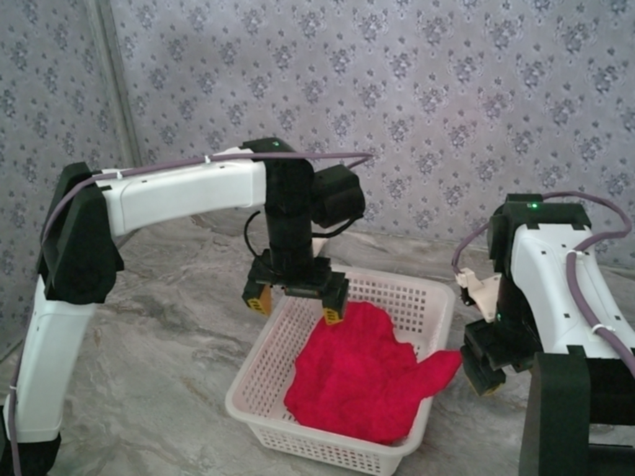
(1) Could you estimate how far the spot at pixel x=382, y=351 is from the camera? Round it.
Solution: Approximately 95 centimetres
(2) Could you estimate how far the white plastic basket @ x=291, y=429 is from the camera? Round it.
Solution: Approximately 81 centimetres
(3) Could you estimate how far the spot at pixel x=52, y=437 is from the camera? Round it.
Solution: Approximately 76 centimetres
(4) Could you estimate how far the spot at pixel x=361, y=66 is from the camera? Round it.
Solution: Approximately 120 centimetres
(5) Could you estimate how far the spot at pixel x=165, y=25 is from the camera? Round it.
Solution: Approximately 129 centimetres
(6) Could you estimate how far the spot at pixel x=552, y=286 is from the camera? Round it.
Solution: Approximately 48 centimetres
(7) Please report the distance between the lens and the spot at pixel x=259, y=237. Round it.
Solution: Approximately 137 centimetres
